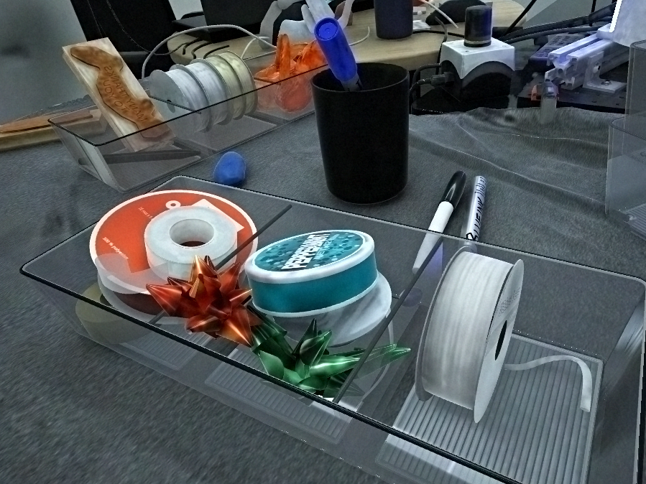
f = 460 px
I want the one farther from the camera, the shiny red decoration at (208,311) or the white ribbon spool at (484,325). The shiny red decoration
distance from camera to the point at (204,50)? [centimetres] Approximately 104.4 cm
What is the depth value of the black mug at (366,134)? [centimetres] Approximately 36.6 cm
